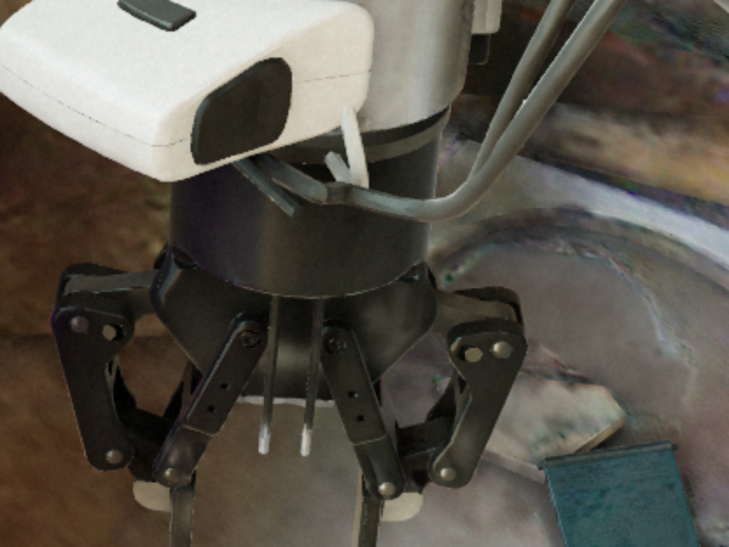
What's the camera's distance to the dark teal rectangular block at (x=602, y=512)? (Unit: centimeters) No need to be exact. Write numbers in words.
Seventy-five centimetres
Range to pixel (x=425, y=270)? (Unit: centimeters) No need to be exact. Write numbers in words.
Fifty-nine centimetres
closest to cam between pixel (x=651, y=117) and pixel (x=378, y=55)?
Pixel (x=378, y=55)
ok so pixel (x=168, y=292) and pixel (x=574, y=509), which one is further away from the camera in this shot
Pixel (x=574, y=509)
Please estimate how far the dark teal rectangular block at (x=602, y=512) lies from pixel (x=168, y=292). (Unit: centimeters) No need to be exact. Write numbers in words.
Twenty-four centimetres
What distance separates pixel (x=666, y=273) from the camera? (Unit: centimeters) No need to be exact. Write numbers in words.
Eighty-five centimetres
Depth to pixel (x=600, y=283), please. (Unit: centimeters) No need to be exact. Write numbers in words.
Eighty-five centimetres
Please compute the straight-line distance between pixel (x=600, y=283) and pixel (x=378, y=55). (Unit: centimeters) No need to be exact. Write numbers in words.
Thirty-five centimetres
